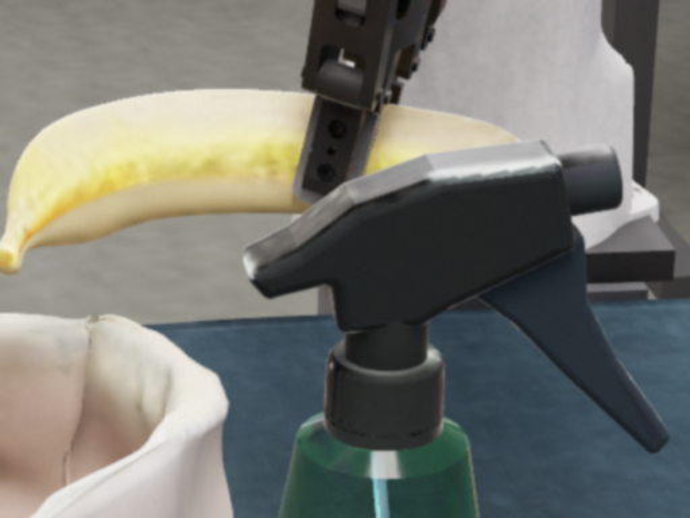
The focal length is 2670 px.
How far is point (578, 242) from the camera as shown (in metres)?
0.596

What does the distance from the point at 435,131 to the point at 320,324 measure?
14.24 inches

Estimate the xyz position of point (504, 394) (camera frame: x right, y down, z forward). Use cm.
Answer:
(7.1, 6.0, 118.0)

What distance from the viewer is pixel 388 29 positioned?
2.762ft

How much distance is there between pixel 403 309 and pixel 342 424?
0.031 metres

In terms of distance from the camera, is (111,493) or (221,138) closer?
(111,493)

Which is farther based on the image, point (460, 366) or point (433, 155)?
point (460, 366)

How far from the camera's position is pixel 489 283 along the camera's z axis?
23.30 inches

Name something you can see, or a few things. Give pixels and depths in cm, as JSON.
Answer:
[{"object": "yellow banana", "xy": [258, 142], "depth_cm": 90.3}]

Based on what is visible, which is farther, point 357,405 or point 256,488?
point 256,488

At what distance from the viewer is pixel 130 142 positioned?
89.6 centimetres

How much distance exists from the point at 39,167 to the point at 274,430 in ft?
0.950

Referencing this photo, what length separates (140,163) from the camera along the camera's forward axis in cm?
89.7

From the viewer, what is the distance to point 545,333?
603mm

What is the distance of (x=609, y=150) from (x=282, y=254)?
76 millimetres

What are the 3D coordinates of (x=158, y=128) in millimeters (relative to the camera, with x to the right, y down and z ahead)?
(-63, -44, 901)

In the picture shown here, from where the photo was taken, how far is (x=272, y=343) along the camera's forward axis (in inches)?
48.22

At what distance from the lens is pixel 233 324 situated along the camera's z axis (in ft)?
4.079
